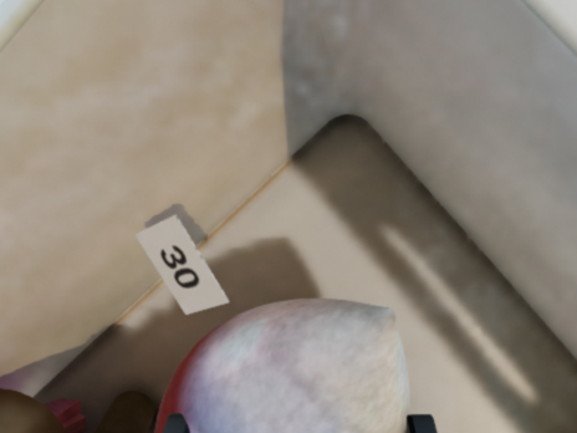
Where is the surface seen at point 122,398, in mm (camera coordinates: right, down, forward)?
(-88, 98, 228)

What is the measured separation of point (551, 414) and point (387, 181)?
0.129 metres

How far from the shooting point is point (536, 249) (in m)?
0.107

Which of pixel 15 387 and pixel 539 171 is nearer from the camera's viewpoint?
pixel 539 171

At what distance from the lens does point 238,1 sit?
0.276 ft

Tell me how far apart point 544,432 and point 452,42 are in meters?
0.196

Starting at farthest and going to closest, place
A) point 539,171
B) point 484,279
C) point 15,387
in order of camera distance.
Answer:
point 15,387
point 484,279
point 539,171

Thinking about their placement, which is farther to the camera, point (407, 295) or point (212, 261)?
point (212, 261)

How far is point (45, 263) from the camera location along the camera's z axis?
12.3 cm

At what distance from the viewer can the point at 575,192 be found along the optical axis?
2.47 inches

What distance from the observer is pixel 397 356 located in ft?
0.315

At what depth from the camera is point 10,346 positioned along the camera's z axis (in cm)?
15.9

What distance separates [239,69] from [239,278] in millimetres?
136

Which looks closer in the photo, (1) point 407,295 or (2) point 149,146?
(2) point 149,146

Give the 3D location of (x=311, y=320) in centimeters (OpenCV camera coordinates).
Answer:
(0.6, 2.5, 10.2)

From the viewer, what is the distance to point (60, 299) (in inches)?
6.05

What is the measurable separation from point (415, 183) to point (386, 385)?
12.1 cm

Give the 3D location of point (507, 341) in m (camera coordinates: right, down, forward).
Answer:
(0.101, 0.057, 0.187)

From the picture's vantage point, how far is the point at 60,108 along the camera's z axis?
7.7 cm

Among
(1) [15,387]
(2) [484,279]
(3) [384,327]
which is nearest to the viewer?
(3) [384,327]

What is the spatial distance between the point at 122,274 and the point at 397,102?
0.423ft

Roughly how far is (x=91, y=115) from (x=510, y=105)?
0.074 metres

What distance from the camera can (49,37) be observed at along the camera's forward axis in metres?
0.064
